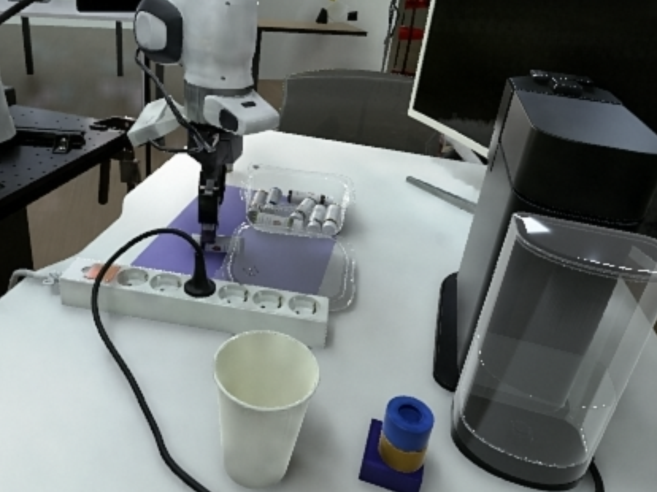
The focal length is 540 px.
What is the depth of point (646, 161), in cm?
42.1
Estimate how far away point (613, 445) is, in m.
0.525
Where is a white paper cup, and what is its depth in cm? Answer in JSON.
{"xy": [276, 383], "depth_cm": 48.7}
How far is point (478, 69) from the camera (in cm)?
96.4
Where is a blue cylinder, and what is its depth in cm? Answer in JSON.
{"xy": [414, 426], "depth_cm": 43.9}
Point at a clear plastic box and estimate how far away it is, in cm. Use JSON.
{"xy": [280, 234], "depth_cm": 77.2}
